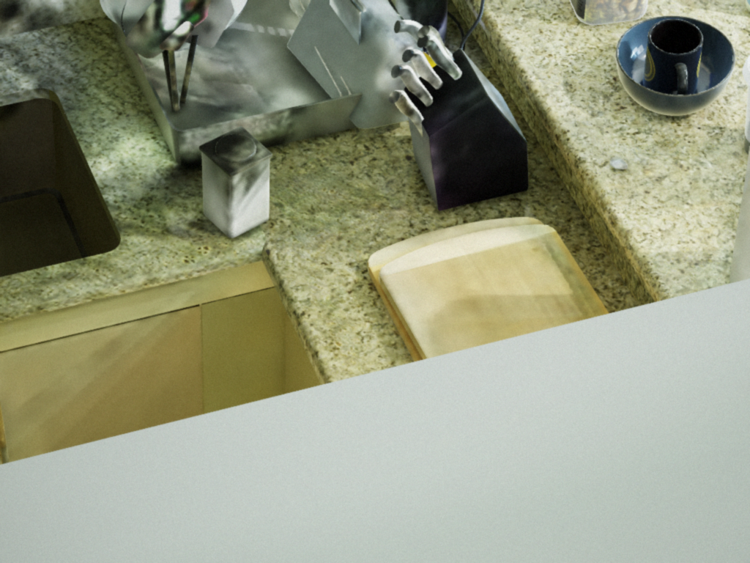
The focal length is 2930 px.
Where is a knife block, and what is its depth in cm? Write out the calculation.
Pixel: (463, 108)
Endpoints: (410, 128), (496, 90)
Size in pixels = √((496 - 410)² + (128 - 90)²) = 94 px
True size ≈ 14.4 cm
Depth = focal length · true size / size in pixels = 2930 · 14.4 / 94 = 448.9 cm
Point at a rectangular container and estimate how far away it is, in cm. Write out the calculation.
Pixel: (242, 203)
Endpoints: (203, 194), (269, 194)
Size in pixels = 269 - 203 = 66 px
True size ≈ 10.1 cm
Depth = focal length · true size / size in pixels = 2930 · 10.1 / 66 = 448.4 cm
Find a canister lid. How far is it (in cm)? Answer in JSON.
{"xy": [242, 150], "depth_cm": 435.2}
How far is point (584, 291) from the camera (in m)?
4.310
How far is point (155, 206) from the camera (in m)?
4.466
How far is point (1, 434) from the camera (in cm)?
446.6
